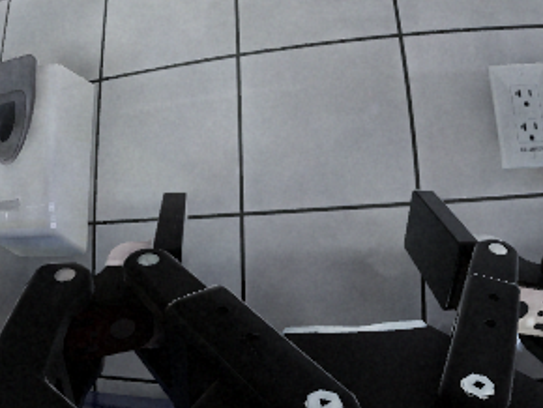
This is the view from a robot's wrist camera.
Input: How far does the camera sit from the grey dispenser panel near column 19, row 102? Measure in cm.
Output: 58.6 cm.
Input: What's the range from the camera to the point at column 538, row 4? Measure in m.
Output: 0.556 m.
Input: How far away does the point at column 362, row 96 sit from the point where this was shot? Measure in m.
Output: 0.592 m.
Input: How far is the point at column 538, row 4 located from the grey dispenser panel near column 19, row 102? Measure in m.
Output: 0.651 m.
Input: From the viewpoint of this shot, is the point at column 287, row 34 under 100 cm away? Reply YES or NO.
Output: YES.
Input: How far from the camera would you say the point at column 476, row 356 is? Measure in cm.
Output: 8.2 cm.
